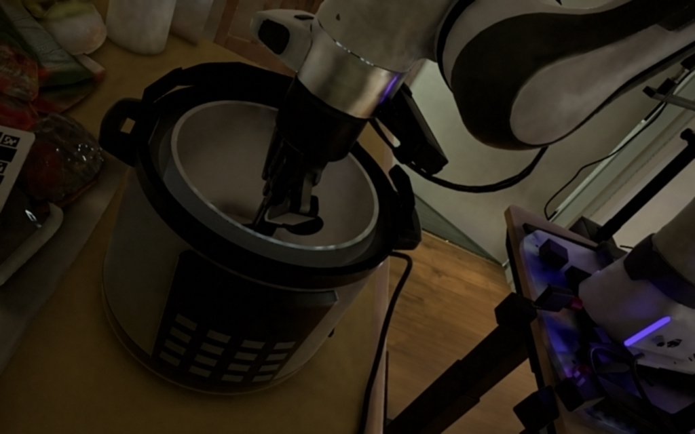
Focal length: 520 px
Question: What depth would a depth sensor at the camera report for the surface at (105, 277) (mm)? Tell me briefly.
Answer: About 519 millimeters from the camera.

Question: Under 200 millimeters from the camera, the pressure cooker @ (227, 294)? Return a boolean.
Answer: false

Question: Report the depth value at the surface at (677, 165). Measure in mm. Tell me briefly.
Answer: That's 1014 millimeters.

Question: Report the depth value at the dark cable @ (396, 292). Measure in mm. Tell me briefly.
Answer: It's about 648 millimeters away.

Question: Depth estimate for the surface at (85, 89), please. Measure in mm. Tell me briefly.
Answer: Roughly 789 millimeters from the viewpoint.

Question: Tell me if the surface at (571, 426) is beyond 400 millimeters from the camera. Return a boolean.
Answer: true

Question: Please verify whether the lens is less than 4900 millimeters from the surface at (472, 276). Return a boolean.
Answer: true

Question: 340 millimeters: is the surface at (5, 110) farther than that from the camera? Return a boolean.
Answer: true

